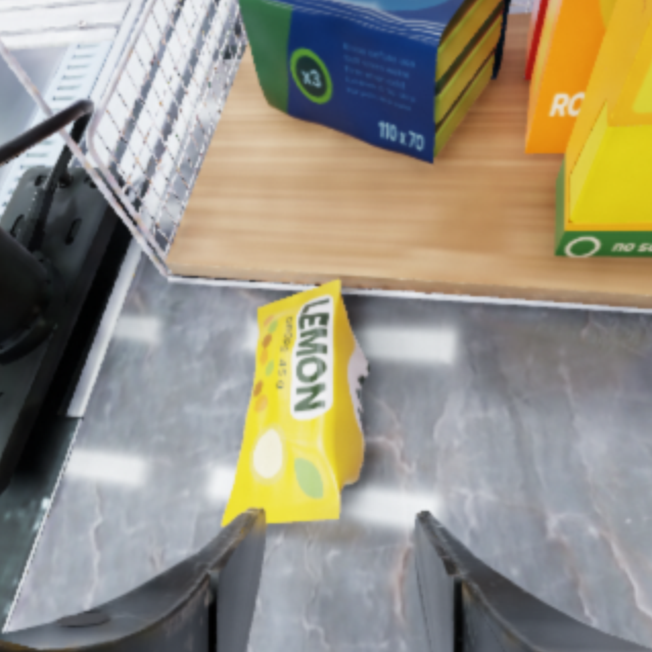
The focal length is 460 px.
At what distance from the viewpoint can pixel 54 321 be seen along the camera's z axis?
0.828 feet

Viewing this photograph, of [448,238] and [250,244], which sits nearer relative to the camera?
[448,238]

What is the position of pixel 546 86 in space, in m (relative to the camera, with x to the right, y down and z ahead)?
(0.102, -0.099, 0.245)

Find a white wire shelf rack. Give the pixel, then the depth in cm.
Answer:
(462,242), 24.9 cm

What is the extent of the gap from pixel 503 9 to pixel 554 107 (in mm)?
65

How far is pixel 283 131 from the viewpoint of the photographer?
319mm

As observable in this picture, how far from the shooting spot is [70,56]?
432 millimetres

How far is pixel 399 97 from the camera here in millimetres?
262

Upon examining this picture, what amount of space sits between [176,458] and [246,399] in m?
0.047

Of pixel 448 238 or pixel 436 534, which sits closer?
pixel 436 534

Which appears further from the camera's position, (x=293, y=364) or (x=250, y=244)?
(x=250, y=244)

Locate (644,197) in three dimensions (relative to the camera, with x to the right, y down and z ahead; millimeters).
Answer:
(129, -45, 201)

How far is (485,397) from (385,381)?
4.9cm

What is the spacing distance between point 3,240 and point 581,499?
0.289 meters

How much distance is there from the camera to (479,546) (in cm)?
17.6

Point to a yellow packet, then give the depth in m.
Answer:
(303, 358), 0.207 m

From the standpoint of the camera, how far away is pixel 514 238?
0.245 m

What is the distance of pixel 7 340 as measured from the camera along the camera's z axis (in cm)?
24.0

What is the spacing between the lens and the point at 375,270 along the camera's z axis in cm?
25.0
